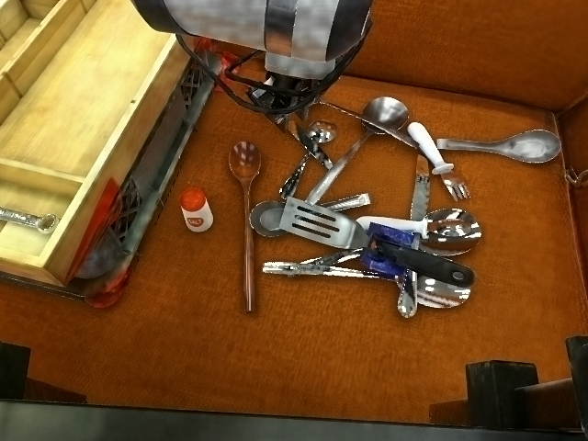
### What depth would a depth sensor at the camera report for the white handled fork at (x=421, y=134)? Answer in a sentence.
The picture puts the white handled fork at (x=421, y=134) at a depth of 60.2cm.

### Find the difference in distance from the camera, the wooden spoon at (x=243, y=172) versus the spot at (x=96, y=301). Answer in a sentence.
The extra depth of the wooden spoon at (x=243, y=172) over the spot at (x=96, y=301) is 9.1cm.

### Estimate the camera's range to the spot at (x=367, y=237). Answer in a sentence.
The distance between the camera and the spot at (x=367, y=237) comes out to 50.1cm.

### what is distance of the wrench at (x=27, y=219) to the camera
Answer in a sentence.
The wrench at (x=27, y=219) lies at roughly 39.7cm from the camera.

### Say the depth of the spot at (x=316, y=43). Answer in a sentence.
In camera coordinates, the spot at (x=316, y=43) has a depth of 30.7cm.

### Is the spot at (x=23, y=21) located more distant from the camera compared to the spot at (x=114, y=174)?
Yes

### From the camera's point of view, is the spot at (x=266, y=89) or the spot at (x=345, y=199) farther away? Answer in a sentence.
Comparing the spot at (x=266, y=89) and the spot at (x=345, y=199), the more distant object is the spot at (x=345, y=199).

